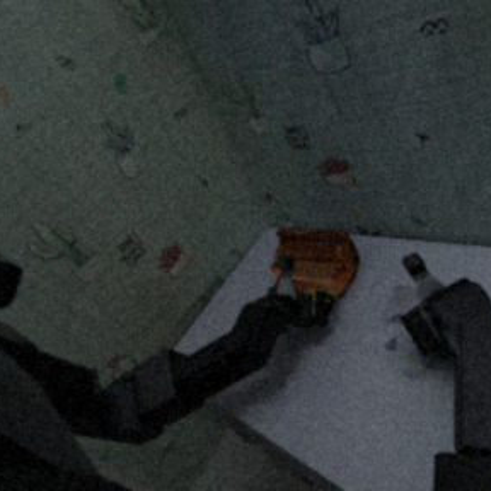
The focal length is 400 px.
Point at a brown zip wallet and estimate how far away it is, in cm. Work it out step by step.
Position in the image: (319, 259)
Edges: (315, 288), (318, 230)
Apparent size = √((318 − 315)² + (288 − 230)²) = 58 px
Physical size ≈ 12.8 cm
Distance = focal length × physical size ÷ apparent size = 400 × 12.8 ÷ 58 = 88.3 cm
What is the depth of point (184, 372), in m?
0.682
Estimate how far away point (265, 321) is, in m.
0.683
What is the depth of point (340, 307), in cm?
82.6
